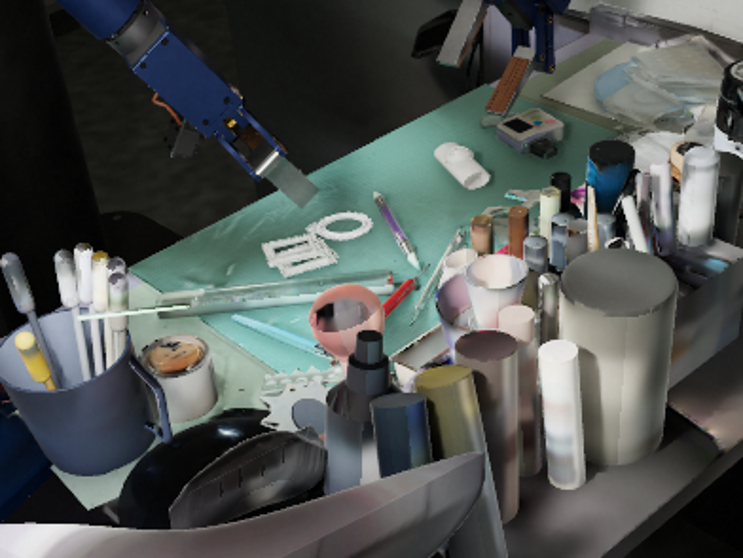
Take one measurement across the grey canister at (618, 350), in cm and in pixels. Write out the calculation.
Real size: about 14.3 cm
Edges: (618, 248), (618, 464)
Size in pixels = 464 - 248 = 216 px
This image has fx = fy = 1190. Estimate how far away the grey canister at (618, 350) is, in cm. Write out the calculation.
Depth = focal length * real size / size in pixels = 1190 * 14.3 / 216 = 78.8 cm
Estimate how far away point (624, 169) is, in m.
0.927
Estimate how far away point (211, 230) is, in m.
1.065
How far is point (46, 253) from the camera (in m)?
1.440
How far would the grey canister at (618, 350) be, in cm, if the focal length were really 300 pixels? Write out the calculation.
Depth = focal length * real size / size in pixels = 300 * 14.3 / 216 = 19.9 cm
